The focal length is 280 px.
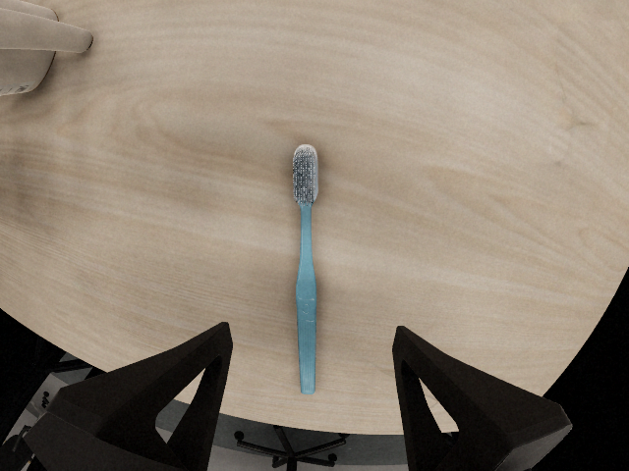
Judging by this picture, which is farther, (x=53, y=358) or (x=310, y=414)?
(x=53, y=358)

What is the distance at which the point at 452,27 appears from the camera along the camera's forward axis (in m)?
0.108

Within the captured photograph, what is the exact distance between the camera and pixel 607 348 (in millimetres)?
566

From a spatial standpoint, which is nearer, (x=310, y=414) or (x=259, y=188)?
(x=259, y=188)

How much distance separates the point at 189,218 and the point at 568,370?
140.3cm

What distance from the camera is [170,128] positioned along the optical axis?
134 millimetres

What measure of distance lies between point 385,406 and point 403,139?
221mm

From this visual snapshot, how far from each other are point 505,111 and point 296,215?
0.134 metres

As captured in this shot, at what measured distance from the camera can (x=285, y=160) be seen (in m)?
0.140

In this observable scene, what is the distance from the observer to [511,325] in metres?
0.182

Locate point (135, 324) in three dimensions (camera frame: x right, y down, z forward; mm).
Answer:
(-145, 72, 190)

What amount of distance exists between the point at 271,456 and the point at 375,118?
2010 mm

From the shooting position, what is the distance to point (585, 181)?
13.4cm

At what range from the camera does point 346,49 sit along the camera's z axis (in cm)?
11.8

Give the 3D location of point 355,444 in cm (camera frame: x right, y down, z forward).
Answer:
(23.7, 121.4, 132.9)

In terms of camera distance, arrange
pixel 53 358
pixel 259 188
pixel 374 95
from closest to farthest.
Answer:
pixel 374 95
pixel 259 188
pixel 53 358

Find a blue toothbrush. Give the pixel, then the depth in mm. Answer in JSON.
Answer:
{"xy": [307, 281], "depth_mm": 160}

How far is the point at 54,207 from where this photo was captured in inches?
6.00
